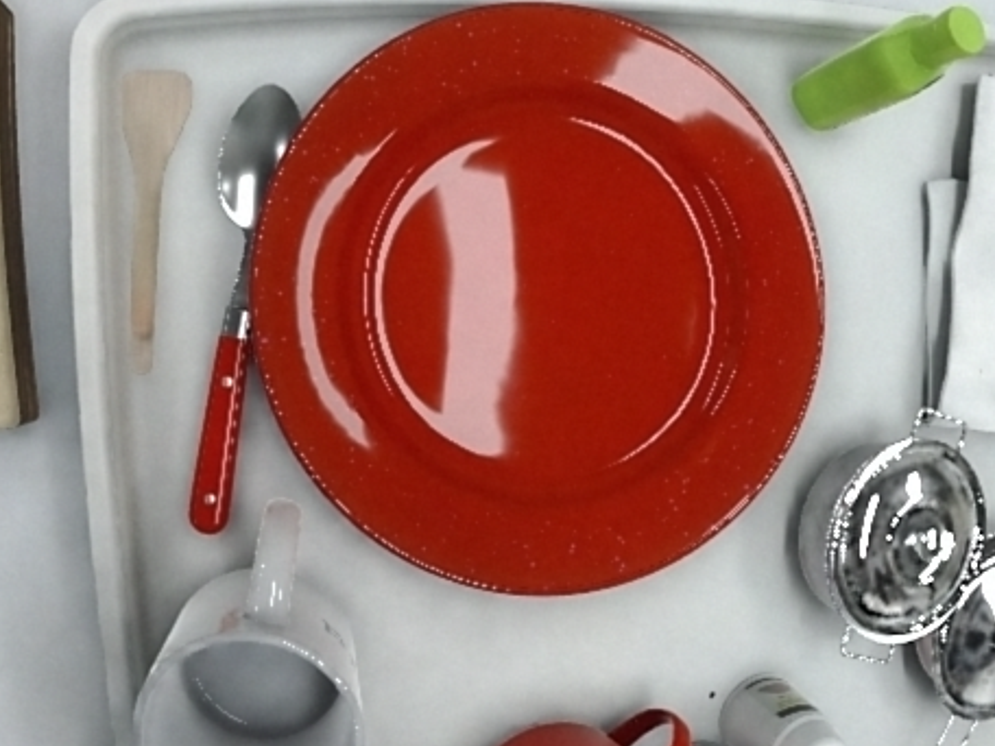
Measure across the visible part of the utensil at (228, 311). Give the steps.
True size ≈ 18.9 cm
Opposite edges: (189, 521), (271, 83)
Size in pixels = √((271 − 189)² + (521 − 83)²) = 446 px
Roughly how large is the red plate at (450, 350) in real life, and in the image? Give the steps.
True size ≈ 25.7 cm
Opposite edges: (536, 2), (536, 597)
Size in pixels = 597 − 2 = 595 px
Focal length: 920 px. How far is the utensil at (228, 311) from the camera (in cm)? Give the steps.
Depth = focal length × true size / size in pixels = 920 × 18.9 / 446 = 39.0 cm
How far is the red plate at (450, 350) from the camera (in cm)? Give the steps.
Depth = focal length × true size / size in pixels = 920 × 25.7 / 595 = 39.7 cm
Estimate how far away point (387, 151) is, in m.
0.382
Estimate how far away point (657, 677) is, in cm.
41.1
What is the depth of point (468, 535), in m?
0.384
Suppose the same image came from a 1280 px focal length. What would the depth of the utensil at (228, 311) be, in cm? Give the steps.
Depth = focal length × true size / size in pixels = 1280 × 18.9 / 446 = 54.2 cm
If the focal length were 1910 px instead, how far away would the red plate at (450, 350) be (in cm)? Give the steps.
Depth = focal length × true size / size in pixels = 1910 × 25.7 / 595 = 82.5 cm
